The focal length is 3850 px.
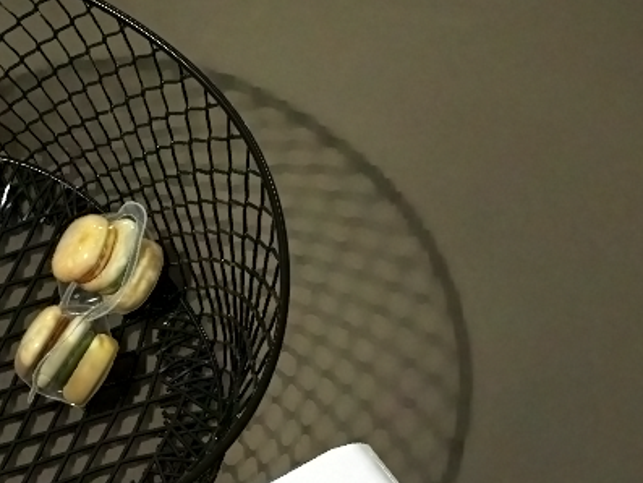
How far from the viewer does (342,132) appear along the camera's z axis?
1.221 m

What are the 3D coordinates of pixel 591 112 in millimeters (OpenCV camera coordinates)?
(85, -41, 1215)

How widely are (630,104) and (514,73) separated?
0.038 metres

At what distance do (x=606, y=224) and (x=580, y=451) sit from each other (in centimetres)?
7.4

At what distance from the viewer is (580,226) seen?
1.202m

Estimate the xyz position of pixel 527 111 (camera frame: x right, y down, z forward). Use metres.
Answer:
(0.065, -0.041, 1.217)

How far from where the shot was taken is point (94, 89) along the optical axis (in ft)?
4.048

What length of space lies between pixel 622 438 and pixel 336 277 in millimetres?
104

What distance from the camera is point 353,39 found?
1231mm

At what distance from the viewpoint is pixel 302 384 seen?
1.193m

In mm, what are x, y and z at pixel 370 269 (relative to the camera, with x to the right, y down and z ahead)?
(15, 9, 1204)

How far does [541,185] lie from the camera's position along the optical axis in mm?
1208

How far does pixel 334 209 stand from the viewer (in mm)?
1212

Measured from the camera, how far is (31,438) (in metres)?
1.190

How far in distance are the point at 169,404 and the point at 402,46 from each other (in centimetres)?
13.9

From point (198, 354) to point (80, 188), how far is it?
6.7 centimetres

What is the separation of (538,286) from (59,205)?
0.155 metres

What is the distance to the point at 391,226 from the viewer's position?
1.208 meters
